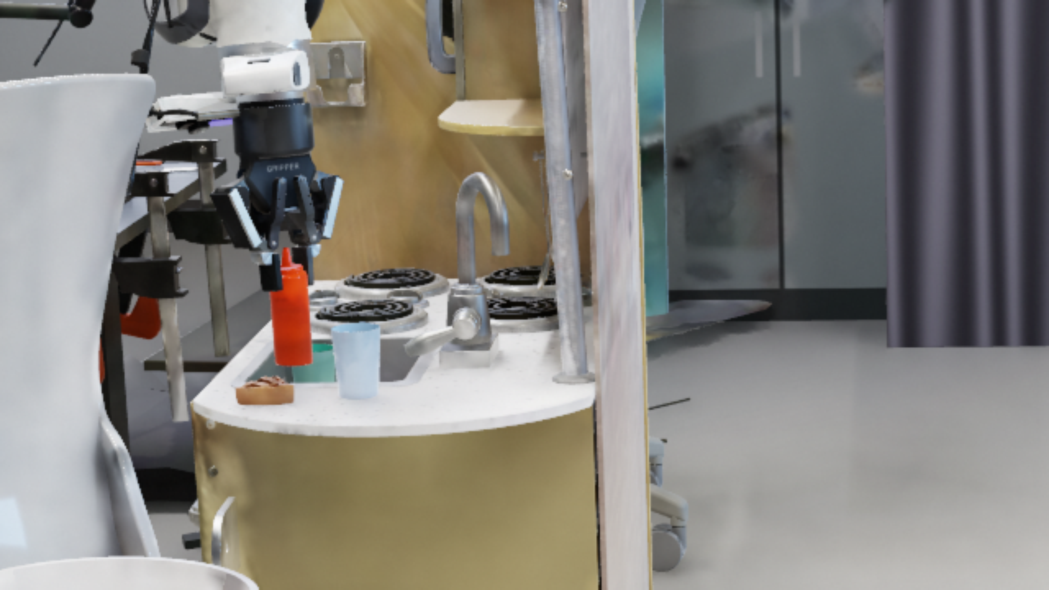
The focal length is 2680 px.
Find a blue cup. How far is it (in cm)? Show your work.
Pixel: (359, 340)
Endpoints: (334, 361), (378, 361)
Apparent size = 378 - 334 = 44 px
Actual size ≈ 4.2 cm
Distance from the camera = focal length · actual size / apparent size = 2680 · 4.2 / 44 = 255.8 cm
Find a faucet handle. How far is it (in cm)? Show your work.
Pixel: (463, 323)
Endpoints: (407, 353), (478, 318)
Apparent size = √((478 - 407)² + (353 - 318)²) = 79 px
Actual size ≈ 7.9 cm
Distance from the camera = focal length · actual size / apparent size = 2680 · 7.9 / 79 = 268.0 cm
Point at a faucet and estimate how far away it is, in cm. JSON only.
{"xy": [497, 205], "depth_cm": 260.9}
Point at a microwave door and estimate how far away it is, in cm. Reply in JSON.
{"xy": [436, 61], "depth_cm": 285.2}
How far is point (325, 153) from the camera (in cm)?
317.8
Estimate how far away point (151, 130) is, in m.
2.491
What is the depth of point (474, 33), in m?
2.821
